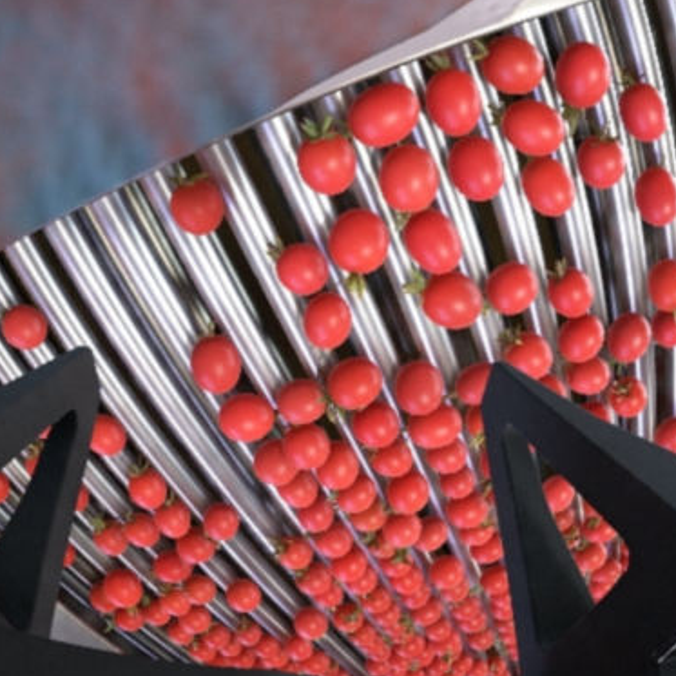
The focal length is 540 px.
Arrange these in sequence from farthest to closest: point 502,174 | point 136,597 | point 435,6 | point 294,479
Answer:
point 136,597 → point 294,479 → point 502,174 → point 435,6

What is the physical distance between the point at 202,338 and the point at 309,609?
0.283 m

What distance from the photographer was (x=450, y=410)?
0.997 feet

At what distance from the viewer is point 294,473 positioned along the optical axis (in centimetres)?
31.7

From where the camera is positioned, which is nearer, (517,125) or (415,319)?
(517,125)

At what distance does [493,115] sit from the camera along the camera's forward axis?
227 mm

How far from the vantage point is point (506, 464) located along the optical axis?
0.108 m

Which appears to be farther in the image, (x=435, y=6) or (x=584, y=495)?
(x=435, y=6)

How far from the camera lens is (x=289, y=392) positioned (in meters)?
0.290

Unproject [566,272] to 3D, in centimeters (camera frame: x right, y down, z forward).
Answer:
(11.9, -3.1, 26.4)

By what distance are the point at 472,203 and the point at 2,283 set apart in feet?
0.936

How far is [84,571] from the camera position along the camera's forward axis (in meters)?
0.414

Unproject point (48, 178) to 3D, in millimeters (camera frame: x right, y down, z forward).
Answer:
(-98, -51, 157)

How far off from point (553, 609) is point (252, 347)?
22.0cm

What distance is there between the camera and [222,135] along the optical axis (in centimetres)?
19.6

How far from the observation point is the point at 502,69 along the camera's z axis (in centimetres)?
20.0

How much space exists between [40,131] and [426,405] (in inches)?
8.88
